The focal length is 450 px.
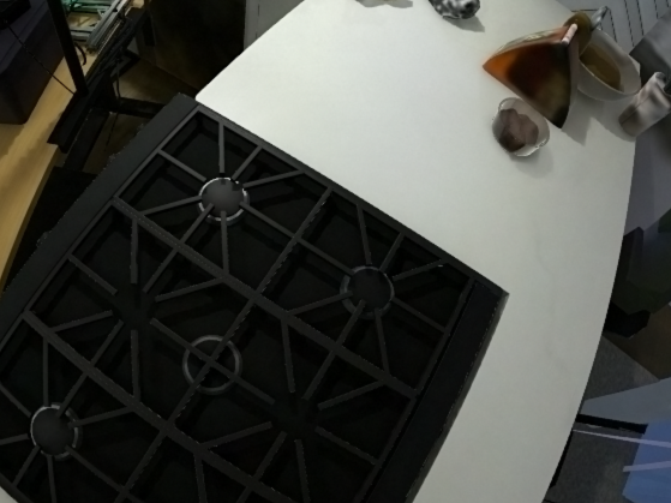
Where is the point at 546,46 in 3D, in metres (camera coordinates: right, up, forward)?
(0.472, 0.455, 0.856)

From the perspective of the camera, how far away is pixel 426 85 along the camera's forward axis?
949 millimetres

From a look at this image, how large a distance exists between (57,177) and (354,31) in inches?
45.93

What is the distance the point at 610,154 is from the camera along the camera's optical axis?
1.010m

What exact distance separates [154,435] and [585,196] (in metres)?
0.997

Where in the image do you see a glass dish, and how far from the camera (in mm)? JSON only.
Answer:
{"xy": [511, 141], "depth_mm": 883}

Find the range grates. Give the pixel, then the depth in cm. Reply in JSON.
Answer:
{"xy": [294, 323], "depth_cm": 66.7}

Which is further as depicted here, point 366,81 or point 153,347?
point 366,81

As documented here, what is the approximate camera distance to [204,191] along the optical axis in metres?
0.736

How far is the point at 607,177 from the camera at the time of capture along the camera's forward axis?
975 mm

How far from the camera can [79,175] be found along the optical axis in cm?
142.4

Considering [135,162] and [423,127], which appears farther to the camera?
[423,127]

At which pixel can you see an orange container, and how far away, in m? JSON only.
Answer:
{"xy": [551, 51], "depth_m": 0.857}

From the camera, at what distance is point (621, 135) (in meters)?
1.054

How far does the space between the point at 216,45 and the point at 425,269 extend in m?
1.212

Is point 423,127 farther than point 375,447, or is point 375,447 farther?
point 423,127

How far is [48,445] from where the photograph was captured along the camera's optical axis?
0.536 meters

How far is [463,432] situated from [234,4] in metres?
1.338

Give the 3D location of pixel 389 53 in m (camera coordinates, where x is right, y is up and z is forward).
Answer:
(0.126, 0.457, 0.966)

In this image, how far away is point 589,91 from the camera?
3.316 ft
